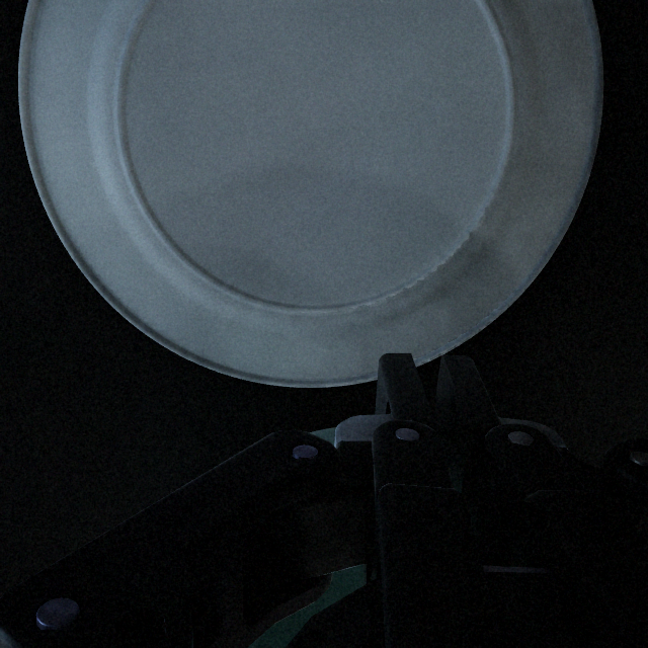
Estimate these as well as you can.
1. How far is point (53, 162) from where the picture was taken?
About 24.1 centimeters
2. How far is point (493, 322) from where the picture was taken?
About 27.3 centimeters
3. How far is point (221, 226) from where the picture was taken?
About 24.3 centimeters
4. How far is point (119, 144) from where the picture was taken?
About 23.2 centimeters
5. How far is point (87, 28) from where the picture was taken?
About 22.5 centimeters
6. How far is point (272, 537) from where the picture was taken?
About 12.4 centimeters
